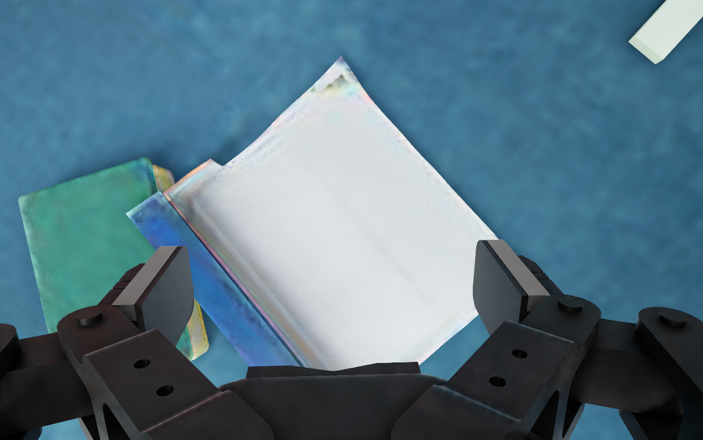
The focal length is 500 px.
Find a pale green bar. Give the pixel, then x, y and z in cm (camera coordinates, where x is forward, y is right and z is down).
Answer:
[659, 25], at (26.4, 16.2, -10.2)

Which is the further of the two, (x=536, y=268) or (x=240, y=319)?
(x=240, y=319)

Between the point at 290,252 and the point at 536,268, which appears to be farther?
the point at 290,252

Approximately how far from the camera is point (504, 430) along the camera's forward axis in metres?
0.064

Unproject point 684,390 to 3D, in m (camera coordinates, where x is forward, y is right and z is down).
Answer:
(0.086, 0.057, 0.029)

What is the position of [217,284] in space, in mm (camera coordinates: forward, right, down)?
(252, -67, 32)

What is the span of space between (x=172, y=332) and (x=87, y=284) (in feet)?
0.515

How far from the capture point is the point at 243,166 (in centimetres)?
28.4

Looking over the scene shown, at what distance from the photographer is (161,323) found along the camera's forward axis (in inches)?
4.90

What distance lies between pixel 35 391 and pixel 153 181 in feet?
0.579

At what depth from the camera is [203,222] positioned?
26.9 cm

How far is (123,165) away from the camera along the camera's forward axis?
10.29 inches

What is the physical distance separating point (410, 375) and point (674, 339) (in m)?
0.052

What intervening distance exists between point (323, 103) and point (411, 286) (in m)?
0.112

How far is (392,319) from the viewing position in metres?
0.276

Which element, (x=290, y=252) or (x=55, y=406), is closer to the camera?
(x=55, y=406)

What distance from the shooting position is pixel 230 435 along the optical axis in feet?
0.207

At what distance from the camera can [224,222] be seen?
0.284 m
